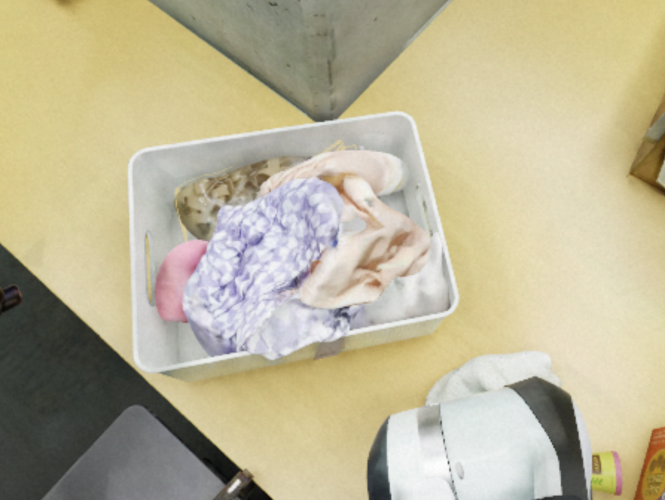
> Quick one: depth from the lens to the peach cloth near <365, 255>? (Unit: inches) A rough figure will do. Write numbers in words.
Twenty-eight inches
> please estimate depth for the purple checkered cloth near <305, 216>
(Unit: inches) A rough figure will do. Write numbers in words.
Thirty inches
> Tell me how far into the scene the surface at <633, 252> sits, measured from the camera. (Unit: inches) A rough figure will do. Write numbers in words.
Thirty-seven inches
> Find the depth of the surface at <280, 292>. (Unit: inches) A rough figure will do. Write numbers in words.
Twenty-nine inches
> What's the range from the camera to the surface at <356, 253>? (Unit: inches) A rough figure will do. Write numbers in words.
Twenty-eight inches
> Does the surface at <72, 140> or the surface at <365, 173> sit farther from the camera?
The surface at <72, 140>
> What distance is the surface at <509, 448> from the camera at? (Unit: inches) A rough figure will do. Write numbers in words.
Twenty inches
